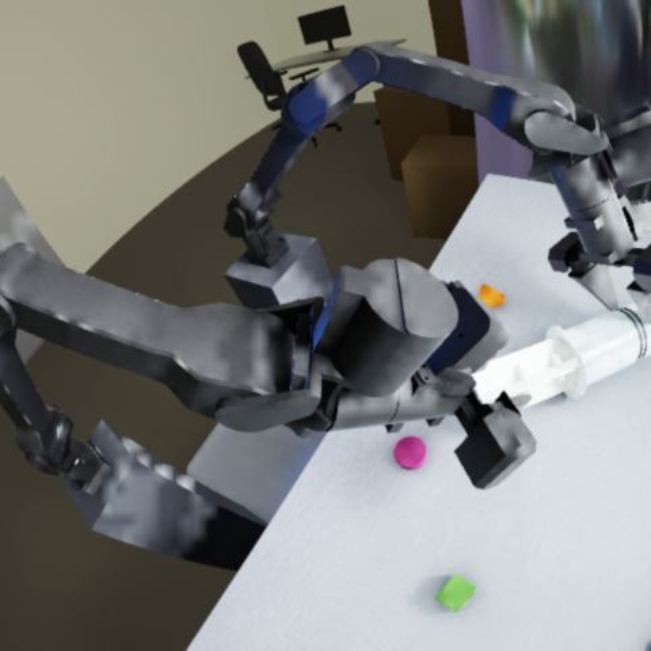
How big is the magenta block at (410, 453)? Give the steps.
Real span ≈ 3.5 cm
Endpoints: (393, 453), (426, 453)
Span in the image = 426 − 393 = 33 px
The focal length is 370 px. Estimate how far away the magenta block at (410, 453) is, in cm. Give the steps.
Distance = focal length × real span ÷ span in the image = 370 × 3.5 ÷ 33 = 39.2 cm
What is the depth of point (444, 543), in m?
0.315
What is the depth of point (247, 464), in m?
0.976
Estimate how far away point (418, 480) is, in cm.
36.3
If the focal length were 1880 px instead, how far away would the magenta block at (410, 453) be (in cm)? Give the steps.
Distance = focal length × real span ÷ span in the image = 1880 × 3.5 ÷ 33 = 199.4 cm
